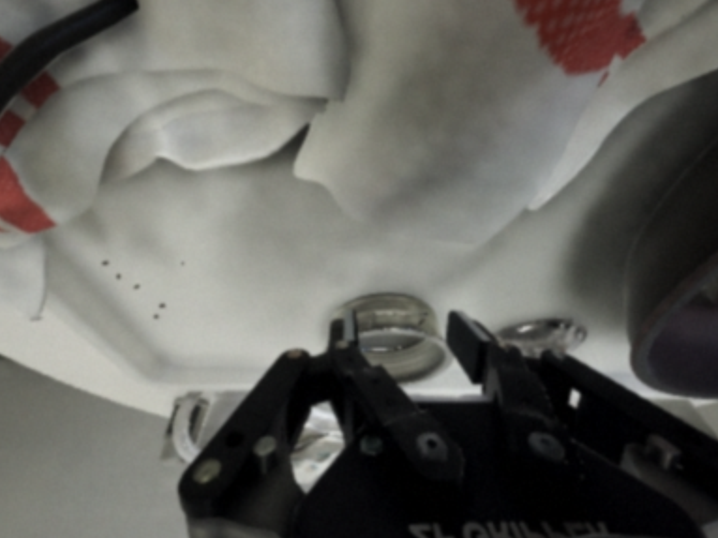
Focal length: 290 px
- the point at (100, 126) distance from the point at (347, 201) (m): 0.09
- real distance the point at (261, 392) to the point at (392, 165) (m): 0.08
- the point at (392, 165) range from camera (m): 0.07
